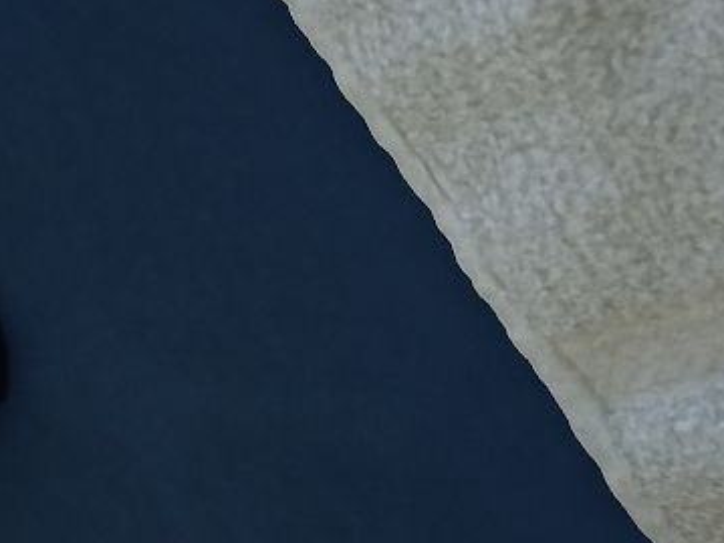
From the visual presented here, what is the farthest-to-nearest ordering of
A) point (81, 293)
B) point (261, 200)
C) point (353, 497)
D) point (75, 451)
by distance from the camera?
point (75, 451)
point (81, 293)
point (353, 497)
point (261, 200)

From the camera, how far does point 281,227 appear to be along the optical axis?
0.285m

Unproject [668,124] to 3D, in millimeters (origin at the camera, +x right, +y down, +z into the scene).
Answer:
(44, -21, 220)

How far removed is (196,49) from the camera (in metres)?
0.274

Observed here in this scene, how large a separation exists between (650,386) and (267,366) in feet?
0.292

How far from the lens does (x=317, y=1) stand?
0.804ft

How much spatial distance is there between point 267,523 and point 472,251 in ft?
0.355

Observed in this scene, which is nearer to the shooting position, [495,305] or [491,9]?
[491,9]

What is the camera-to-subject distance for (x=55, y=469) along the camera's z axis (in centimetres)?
38.0

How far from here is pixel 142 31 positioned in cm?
28.0

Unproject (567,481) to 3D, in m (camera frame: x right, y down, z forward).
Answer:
(0.037, 0.037, 0.273)

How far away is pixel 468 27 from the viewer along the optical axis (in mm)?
230

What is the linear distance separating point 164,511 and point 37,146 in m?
0.095

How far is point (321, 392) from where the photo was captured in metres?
0.302

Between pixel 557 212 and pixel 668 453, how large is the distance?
4.4 centimetres

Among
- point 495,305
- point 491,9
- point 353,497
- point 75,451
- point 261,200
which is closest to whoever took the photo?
point 491,9

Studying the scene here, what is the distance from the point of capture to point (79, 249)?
327mm

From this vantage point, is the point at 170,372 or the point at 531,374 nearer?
the point at 531,374

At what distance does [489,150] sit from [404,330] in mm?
49

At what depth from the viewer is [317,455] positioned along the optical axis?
31.3 cm

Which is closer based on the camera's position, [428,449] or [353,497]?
[428,449]

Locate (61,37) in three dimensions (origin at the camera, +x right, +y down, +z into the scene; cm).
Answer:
(-5.9, -4.6, 29.5)

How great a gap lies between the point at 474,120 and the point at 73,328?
13.7 centimetres
